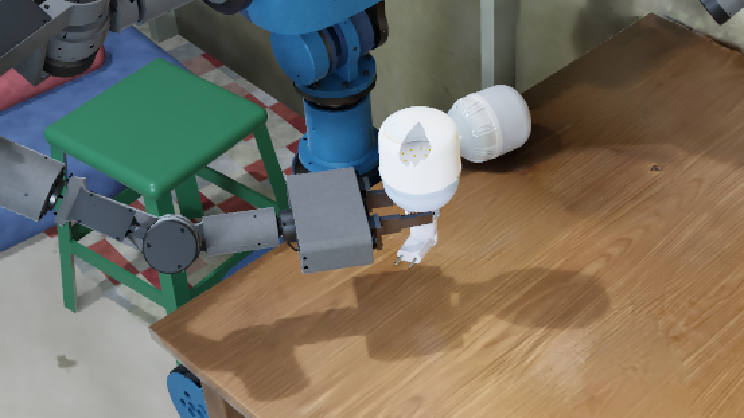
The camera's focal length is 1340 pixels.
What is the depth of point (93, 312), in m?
2.755
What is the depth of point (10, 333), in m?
2.708
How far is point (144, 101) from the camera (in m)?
2.527
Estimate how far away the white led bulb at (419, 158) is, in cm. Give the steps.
Real size ~ 12.3 cm
Opposite edges: (418, 106), (422, 212)
Size in the image = sqrt((422 - 418)**2 + (212 - 106)**2) = 106 px
Depth = focal length * real size / size in the image = 1340 * 12.3 / 106 = 155.5 cm
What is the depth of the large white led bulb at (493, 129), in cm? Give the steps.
Real size ~ 9.3 cm
Opposite edges: (480, 91), (502, 154)
Size in the image = sqrt((502 - 480)**2 + (154 - 91)**2) = 67 px
Depth = focal length * real size / size in the image = 1340 * 9.3 / 67 = 186.0 cm
